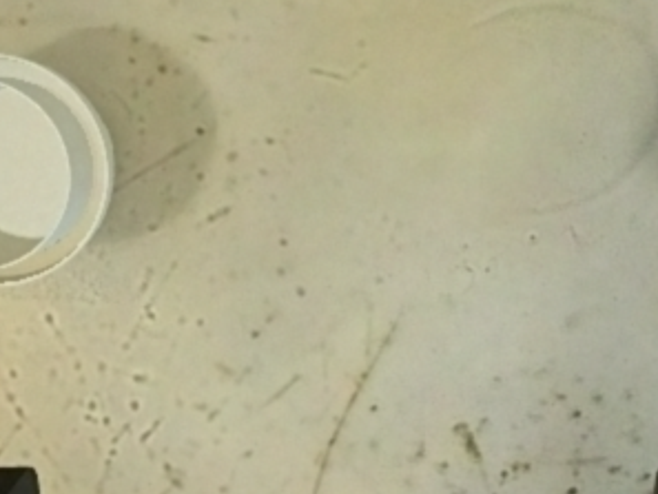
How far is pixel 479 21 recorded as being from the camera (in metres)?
0.375

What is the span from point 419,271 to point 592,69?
9.6 cm

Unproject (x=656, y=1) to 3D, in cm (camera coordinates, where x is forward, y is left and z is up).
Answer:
(37.3, -11.7, 8.8)

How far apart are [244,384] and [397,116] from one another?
0.372 feet

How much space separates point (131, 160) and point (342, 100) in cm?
7.8

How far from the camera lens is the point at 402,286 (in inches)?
15.34

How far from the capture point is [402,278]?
0.389 meters

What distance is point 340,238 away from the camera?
1.270 ft

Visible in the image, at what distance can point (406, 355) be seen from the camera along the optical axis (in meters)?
0.393

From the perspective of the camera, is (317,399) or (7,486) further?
(317,399)

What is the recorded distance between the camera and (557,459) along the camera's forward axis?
39.9 cm

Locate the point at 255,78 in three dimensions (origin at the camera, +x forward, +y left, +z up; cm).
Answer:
(37.8, 2.6, 6.0)

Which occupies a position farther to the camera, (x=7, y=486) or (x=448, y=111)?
(x=448, y=111)

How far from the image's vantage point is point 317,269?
389 millimetres

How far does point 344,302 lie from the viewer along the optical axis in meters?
0.391

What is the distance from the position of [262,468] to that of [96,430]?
63 mm

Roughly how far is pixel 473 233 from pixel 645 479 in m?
0.115

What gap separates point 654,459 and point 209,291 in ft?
0.585

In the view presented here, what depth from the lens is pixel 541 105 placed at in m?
0.379

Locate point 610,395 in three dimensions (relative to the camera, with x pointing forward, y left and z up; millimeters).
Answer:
(395, -105, -55)
